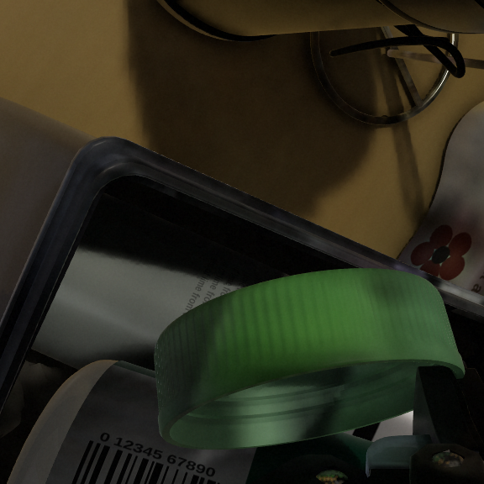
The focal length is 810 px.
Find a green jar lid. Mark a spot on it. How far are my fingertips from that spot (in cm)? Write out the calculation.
Where the fingertips would meet: pixel (443, 410), depth ≈ 16.9 cm
Green jar lid: pixel (220, 368), depth ≈ 13.5 cm
Ahead = object depth − fingertip depth = 13.5 − 16.9 = -3.4 cm
Right of the fingertips ≈ -4.3 cm
Down from the fingertips ≈ -1.4 cm
Distance = √(ahead² + right² + down²) = √((-3.4)² + (-4.3)² + (-1.4)²) = 5.7 cm
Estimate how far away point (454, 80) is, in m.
0.665
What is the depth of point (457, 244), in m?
0.640
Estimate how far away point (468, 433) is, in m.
0.136
